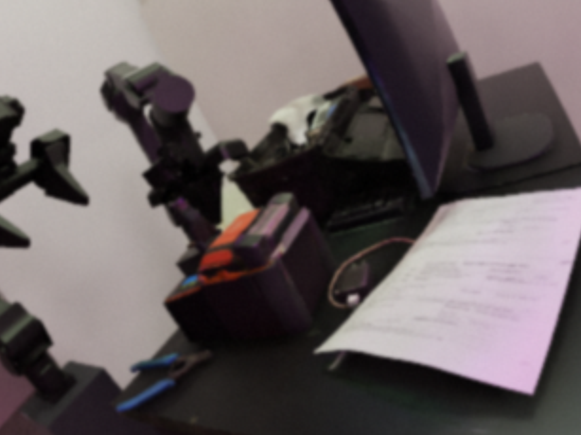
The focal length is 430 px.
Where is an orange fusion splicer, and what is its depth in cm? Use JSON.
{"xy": [271, 241], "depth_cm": 48.8}
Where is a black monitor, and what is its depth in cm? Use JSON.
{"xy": [432, 67], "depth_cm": 55.2}
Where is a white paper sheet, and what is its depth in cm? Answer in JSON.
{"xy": [498, 284], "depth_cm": 34.4}
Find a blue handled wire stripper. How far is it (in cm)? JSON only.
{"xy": [199, 358], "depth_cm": 51.9}
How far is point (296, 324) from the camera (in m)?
0.484
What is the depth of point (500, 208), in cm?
46.4
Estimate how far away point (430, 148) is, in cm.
50.5
